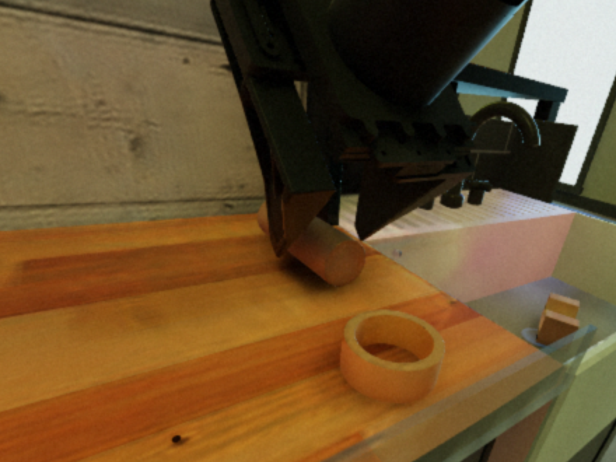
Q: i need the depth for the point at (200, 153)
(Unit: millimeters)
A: 296 millimeters
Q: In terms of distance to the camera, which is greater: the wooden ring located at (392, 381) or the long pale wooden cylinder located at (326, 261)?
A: The long pale wooden cylinder
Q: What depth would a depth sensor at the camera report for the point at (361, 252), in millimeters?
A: 210 millimeters
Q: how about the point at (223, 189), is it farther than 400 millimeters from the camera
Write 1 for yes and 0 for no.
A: 0
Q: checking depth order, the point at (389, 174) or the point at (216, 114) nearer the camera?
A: The point at (389, 174)
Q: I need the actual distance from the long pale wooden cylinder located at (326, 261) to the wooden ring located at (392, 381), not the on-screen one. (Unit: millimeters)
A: 86 millimeters
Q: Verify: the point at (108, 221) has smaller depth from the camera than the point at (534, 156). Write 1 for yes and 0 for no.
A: 1
